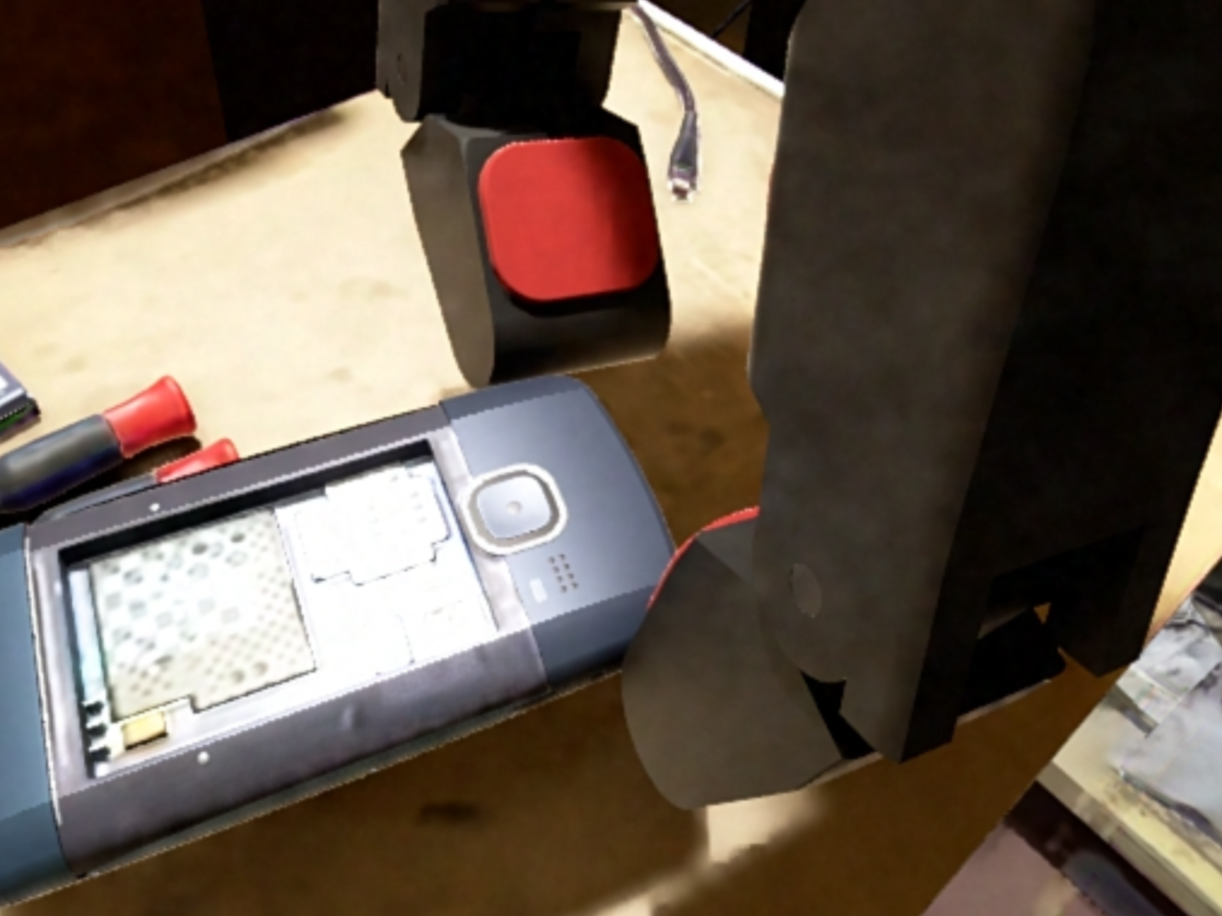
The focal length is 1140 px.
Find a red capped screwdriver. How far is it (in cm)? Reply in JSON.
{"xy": [90, 456], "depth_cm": 25.6}
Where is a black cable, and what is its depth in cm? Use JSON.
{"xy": [685, 174], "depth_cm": 36.2}
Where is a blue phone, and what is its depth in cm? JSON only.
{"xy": [239, 630], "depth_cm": 17.9}
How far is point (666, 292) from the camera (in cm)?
22.4
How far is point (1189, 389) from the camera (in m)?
0.119
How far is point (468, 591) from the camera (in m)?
0.187
